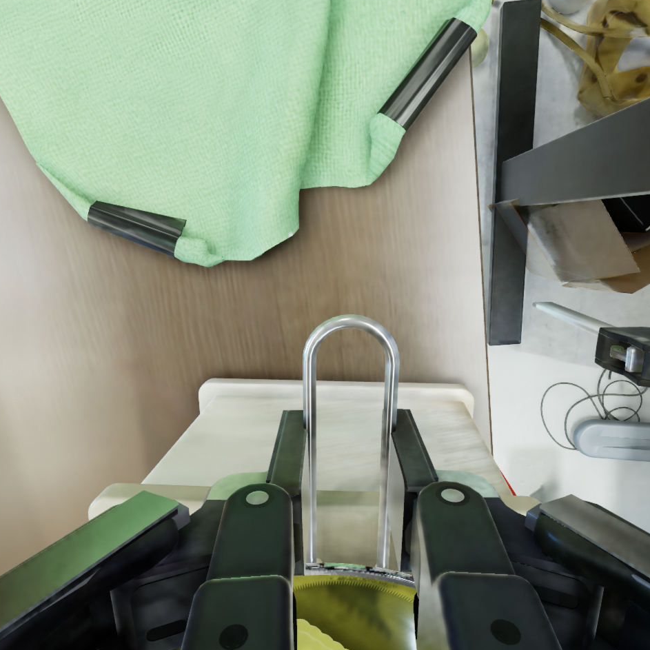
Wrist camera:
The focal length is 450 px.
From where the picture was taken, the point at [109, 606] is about 0.08 metres away.
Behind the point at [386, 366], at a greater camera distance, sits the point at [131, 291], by 0.14 metres.
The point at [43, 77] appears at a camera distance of 0.22 metres.
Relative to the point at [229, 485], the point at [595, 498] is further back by 0.90 metres.
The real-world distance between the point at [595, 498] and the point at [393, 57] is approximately 1.10 metres.
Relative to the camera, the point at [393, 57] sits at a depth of 0.21 metres.
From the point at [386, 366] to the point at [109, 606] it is 0.07 metres.
